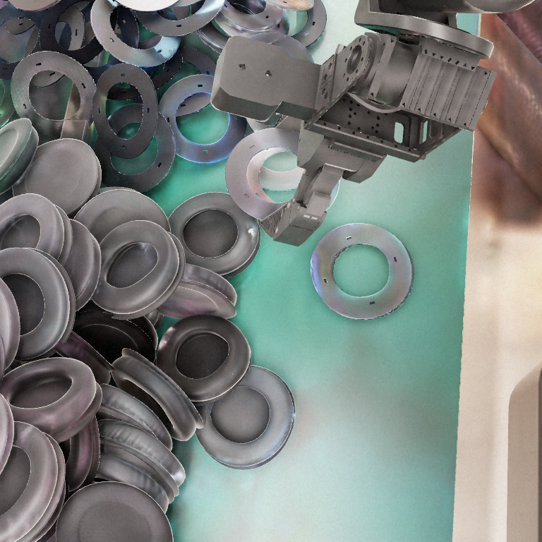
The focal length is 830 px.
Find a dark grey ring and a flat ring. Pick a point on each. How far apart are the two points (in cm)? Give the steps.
Dark grey ring: pixel (140, 259), depth: about 76.6 cm
Flat ring: pixel (275, 136), depth: about 80.6 cm
Difference across the image: about 17.6 cm
Depth difference = 80.6 - 76.6 = 4.0 cm
Total distance = sqrt(difference across the image^2 + depth difference^2) = sqrt(17.6^2 + 4.0^2) = 18.0 cm
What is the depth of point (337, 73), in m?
0.579
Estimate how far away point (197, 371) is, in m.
0.781
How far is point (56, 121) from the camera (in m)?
0.897
